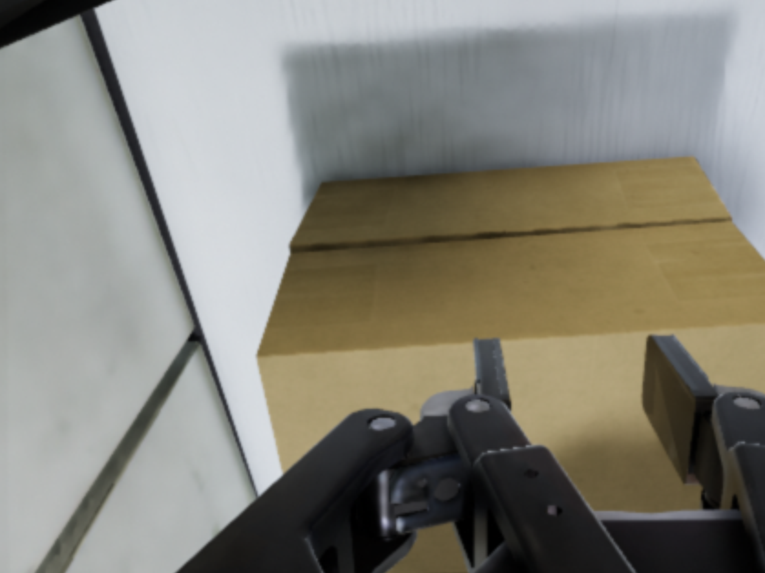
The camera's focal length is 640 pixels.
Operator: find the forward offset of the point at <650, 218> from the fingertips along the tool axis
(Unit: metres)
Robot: About 0.156 m
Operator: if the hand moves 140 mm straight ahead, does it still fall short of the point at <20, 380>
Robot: No
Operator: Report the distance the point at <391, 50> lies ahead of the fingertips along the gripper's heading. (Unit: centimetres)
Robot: About 20.8 cm
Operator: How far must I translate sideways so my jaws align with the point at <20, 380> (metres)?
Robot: Left: 0.225 m
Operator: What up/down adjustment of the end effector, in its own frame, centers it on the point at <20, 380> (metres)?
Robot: Down: 0.052 m
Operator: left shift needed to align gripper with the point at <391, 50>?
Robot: Yes
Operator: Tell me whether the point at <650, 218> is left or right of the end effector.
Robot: Right
